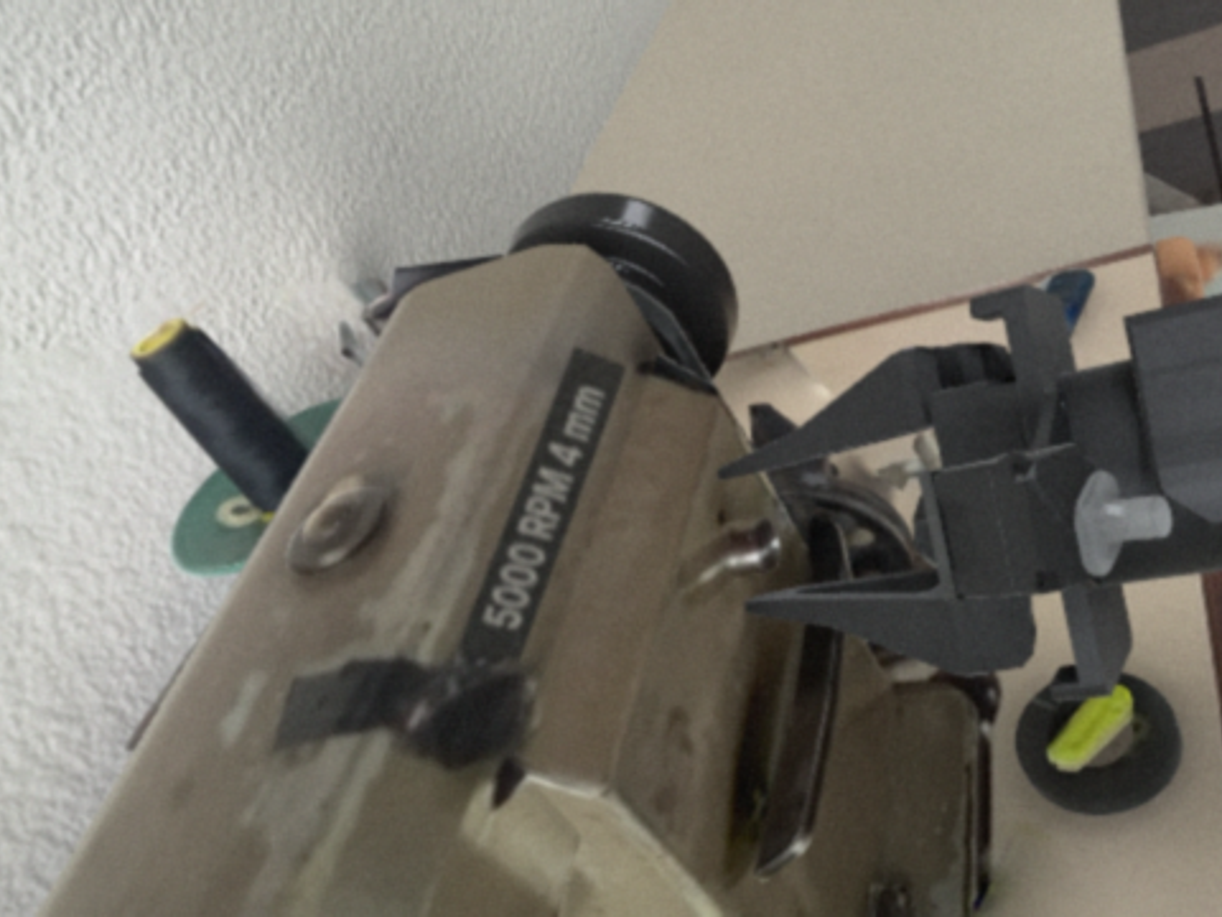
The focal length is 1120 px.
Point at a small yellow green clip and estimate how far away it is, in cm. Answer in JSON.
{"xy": [1078, 734], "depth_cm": 38.5}
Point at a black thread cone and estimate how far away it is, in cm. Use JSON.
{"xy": [166, 352], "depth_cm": 54.7}
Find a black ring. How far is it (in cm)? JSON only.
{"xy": [1047, 719], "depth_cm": 40.1}
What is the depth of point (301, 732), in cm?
22.4
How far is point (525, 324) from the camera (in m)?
0.313
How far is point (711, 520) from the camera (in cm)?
33.7
